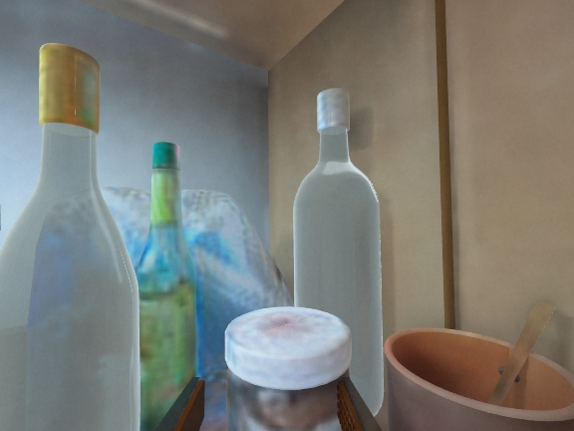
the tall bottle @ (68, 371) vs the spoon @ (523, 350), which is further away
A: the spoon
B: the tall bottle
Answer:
A: the spoon
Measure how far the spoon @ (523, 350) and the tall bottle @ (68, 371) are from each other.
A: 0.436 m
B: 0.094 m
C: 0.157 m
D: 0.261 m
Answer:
D: 0.261 m
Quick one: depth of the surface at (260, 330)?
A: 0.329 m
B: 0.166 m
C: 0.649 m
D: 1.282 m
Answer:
B: 0.166 m
